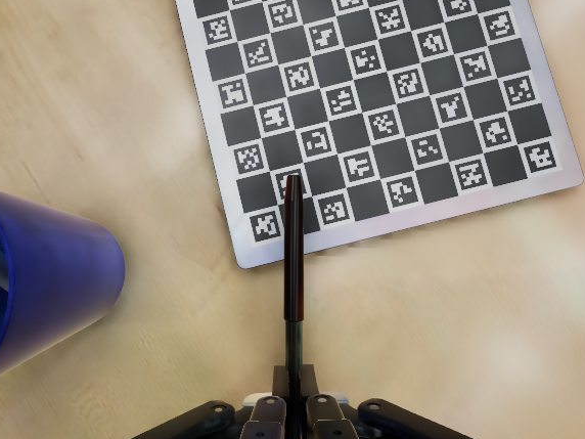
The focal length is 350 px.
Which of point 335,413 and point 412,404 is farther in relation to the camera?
point 412,404

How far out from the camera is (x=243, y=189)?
0.20m

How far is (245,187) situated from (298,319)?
0.08 meters

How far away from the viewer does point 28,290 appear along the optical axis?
4.44 inches

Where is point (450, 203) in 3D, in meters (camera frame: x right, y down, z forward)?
(0.089, -0.009, 0.196)

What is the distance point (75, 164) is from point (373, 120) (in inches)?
7.05

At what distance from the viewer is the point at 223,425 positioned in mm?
118

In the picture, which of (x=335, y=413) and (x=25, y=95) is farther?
(x=25, y=95)

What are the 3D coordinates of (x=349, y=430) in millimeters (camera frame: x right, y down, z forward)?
(17, 62, 103)

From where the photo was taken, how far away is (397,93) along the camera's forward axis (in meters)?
0.20

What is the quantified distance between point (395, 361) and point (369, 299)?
38 mm

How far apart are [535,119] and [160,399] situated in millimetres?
267

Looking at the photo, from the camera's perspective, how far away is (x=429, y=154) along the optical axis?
0.20 metres

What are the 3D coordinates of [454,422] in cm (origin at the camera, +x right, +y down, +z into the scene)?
(9.0, 11.3, 19.5)

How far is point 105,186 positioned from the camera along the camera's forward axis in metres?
0.20

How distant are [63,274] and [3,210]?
33mm

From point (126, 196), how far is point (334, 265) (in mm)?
130

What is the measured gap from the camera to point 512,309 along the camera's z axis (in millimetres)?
199

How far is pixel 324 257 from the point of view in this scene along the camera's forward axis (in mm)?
201

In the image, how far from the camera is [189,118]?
207mm
